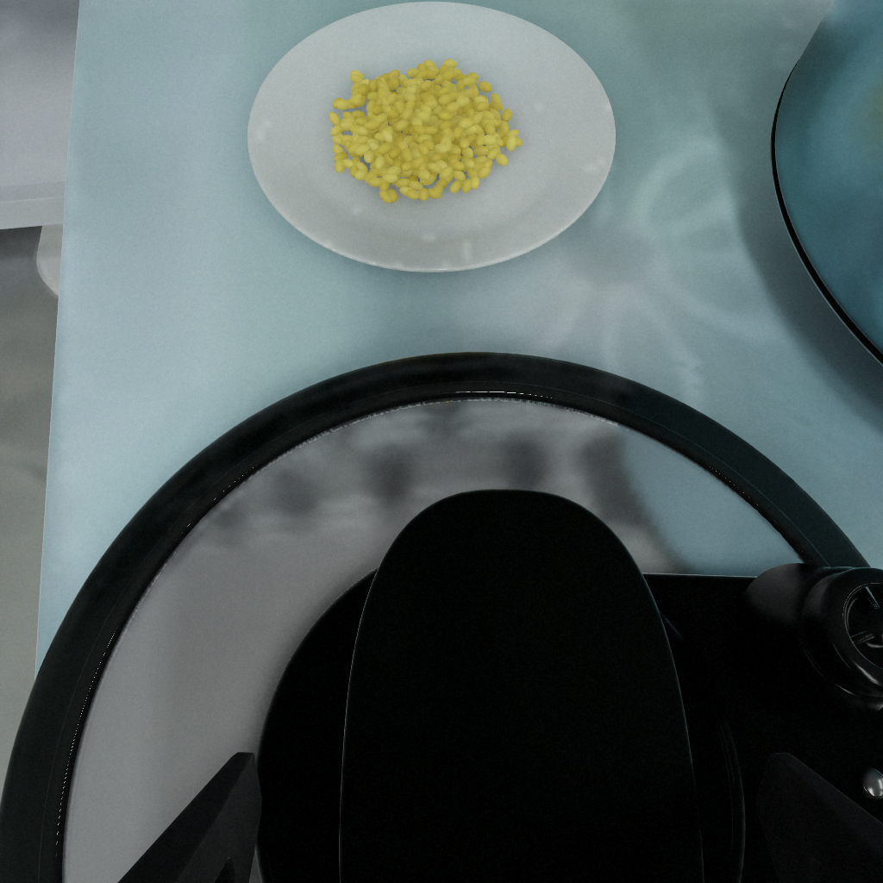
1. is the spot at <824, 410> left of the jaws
no
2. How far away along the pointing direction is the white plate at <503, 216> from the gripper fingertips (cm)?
19.0 cm more.
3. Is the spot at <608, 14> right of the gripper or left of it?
Confirmed: right.
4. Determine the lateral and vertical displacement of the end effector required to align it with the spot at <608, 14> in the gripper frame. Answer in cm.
Move 7.1 cm to the right and 16.6 cm up.
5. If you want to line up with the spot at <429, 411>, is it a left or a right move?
I'm going with left.
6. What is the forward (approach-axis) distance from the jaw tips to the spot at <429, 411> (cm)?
Approximately 9.4 cm.
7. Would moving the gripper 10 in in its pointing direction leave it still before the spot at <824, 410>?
no
